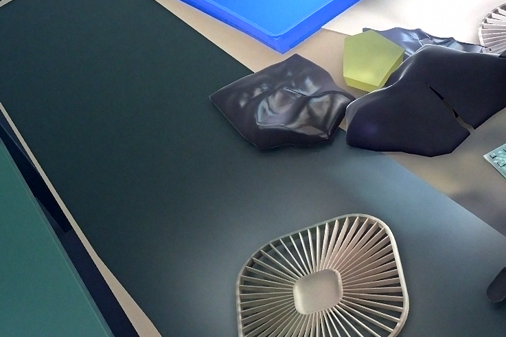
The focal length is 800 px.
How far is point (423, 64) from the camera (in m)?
0.859
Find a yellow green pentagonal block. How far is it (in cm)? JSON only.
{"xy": [369, 70], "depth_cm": 92.0}
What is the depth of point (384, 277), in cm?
69.9
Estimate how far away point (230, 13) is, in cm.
110.4
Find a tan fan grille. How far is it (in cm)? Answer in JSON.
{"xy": [335, 270], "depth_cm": 71.4}
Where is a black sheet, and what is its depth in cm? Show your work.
Position in the image: (474, 79)
Endpoints: (371, 150), (494, 53)
Size in pixels = sqrt((494 - 371)**2 + (150 - 53)**2) = 157 px
True size ~ 16.4 cm
Depth = focal length * true size / size in pixels = 800 * 16.4 / 157 = 83.6 cm
